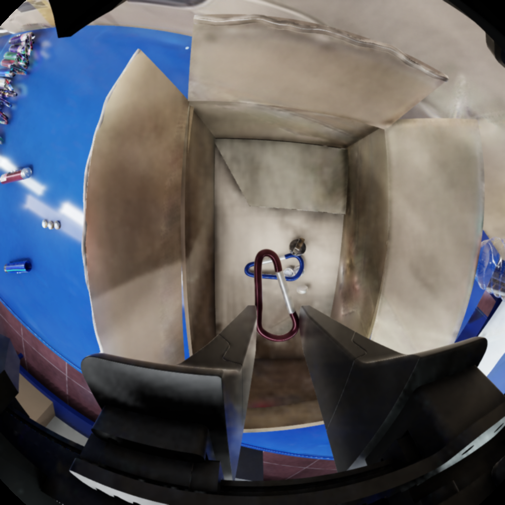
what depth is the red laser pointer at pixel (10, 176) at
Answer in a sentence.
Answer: From the viewpoint of this photo, the red laser pointer at pixel (10, 176) is 0.151 m away.
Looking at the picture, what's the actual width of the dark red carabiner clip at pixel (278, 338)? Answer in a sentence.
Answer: Width-wise, the dark red carabiner clip at pixel (278, 338) comes in at 0.016 m.
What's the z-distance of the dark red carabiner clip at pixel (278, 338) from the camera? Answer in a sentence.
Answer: The dark red carabiner clip at pixel (278, 338) appears at a camera distance of 0.107 m.
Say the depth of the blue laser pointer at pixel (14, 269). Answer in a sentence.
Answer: The distance from the camera to the blue laser pointer at pixel (14, 269) is 0.176 m.
